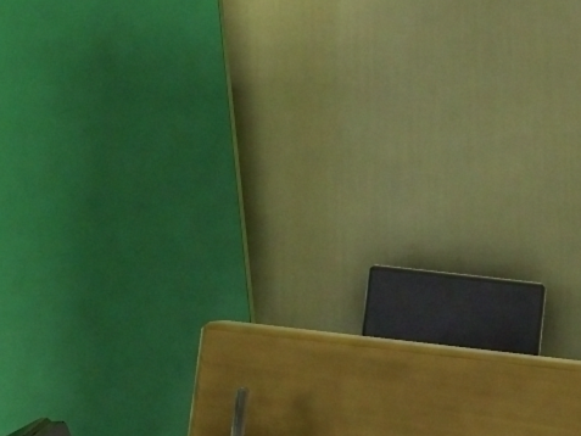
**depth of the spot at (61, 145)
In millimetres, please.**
Its depth is about 233mm.

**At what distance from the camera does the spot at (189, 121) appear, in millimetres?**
Roughly 230mm from the viewpoint.

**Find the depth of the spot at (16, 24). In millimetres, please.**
I'd estimate 236mm.

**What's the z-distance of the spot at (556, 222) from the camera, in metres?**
Its depth is about 0.222m.

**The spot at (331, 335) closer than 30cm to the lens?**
yes

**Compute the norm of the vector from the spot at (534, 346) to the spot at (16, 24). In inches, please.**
~4.3in

